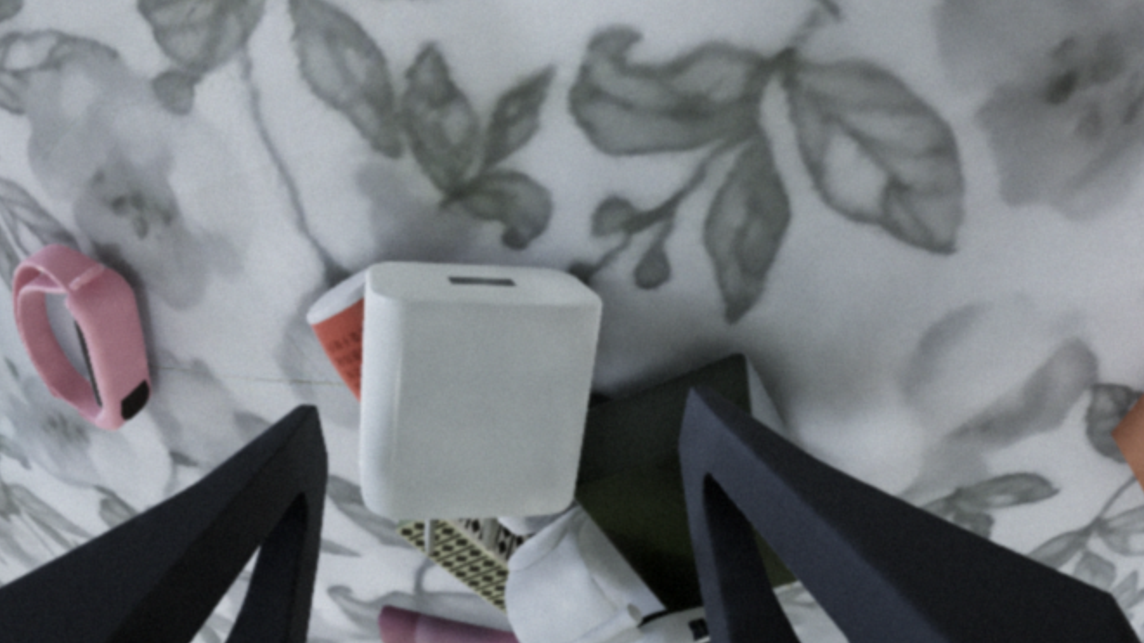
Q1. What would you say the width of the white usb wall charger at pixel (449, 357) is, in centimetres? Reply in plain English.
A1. 4.0 centimetres or so.

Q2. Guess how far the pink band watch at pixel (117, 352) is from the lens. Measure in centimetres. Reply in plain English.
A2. 16.5 centimetres from the camera.

